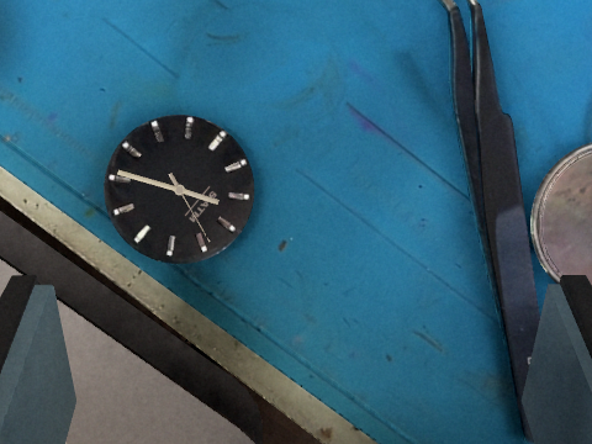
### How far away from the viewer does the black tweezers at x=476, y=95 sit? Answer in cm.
The distance between the lens and the black tweezers at x=476, y=95 is 18.9 centimetres.

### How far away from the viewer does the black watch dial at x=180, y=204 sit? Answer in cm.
The distance between the lens and the black watch dial at x=180, y=204 is 19.0 centimetres.

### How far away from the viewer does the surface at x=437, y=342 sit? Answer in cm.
The distance between the lens and the surface at x=437, y=342 is 20.3 centimetres.

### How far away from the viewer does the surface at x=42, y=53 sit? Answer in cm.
The distance between the lens and the surface at x=42, y=53 is 18.9 centimetres.

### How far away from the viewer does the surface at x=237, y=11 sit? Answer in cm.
The distance between the lens and the surface at x=237, y=11 is 19.3 centimetres.

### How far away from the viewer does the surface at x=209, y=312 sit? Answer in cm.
The distance between the lens and the surface at x=209, y=312 is 19.6 centimetres.

